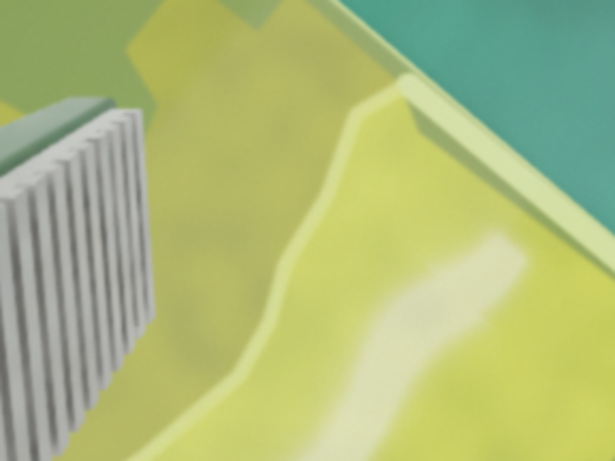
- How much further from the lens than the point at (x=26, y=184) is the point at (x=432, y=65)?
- 16.5 cm
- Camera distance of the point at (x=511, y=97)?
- 25.0 cm
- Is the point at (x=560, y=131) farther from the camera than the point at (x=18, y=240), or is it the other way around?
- the point at (x=560, y=131)
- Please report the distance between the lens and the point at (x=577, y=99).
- 24.9 cm
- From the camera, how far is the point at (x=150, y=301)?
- 12.1 cm
